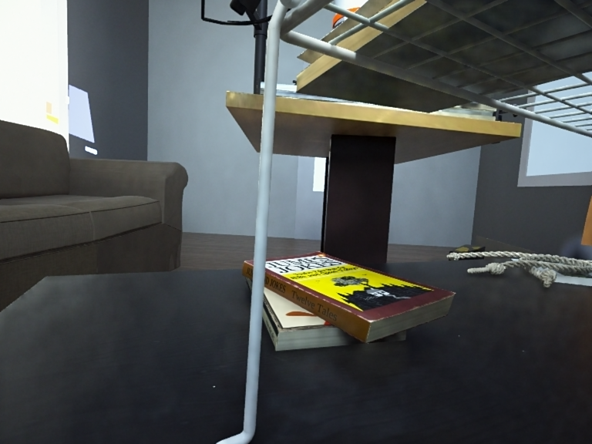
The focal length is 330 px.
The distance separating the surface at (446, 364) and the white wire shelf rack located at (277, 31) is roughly 8.9 inches.
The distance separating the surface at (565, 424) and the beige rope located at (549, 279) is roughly 12.7 inches.
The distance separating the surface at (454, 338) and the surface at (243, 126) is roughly 25.7 inches.
